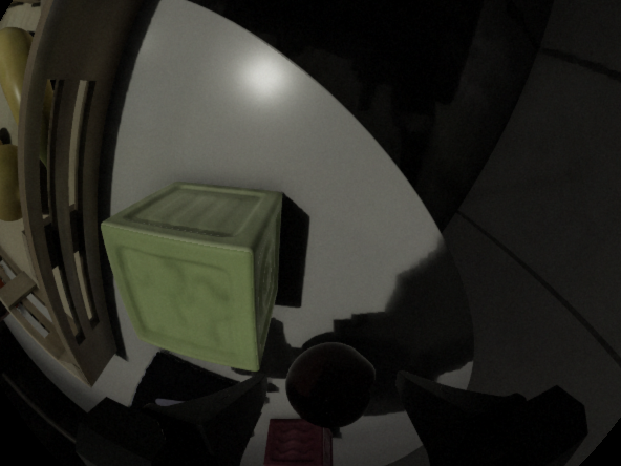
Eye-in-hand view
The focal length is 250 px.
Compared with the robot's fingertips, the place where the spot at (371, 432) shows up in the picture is lower.
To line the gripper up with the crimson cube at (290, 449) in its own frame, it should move 3 centimeters to the left and 11 centimeters down.
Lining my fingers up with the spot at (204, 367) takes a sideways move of 10 centimeters to the left.
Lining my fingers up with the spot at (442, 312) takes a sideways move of 7 centimeters to the right.
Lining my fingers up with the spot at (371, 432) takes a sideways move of 5 centimeters to the right.
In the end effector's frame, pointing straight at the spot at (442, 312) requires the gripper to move up.
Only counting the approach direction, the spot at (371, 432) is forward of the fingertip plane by 8 centimeters.
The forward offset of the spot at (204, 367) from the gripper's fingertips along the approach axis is 3 centimeters.
